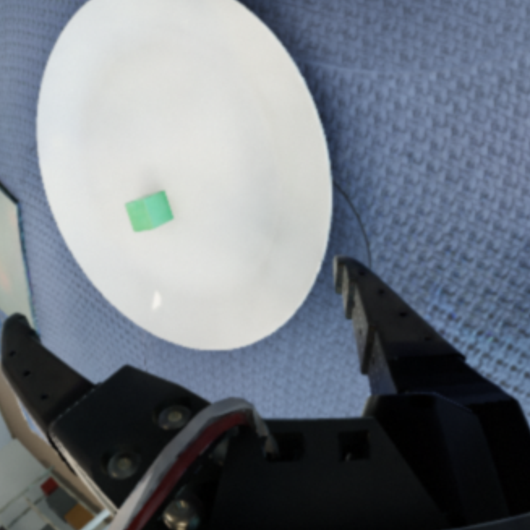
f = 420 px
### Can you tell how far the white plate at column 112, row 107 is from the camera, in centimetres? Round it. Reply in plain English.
From the viewpoint of this photo, the white plate at column 112, row 107 is 26 cm away.

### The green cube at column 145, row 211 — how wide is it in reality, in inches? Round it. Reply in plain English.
From the image, the width of the green cube at column 145, row 211 is estimated at 1 in.

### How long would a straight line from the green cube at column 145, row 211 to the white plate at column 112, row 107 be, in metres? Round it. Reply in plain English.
In the real scene, the green cube at column 145, row 211 and the white plate at column 112, row 107 are separated by 0.08 m, point to point.

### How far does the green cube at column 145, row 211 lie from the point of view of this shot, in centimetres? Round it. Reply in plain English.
The depth of the green cube at column 145, row 211 is 25 cm.

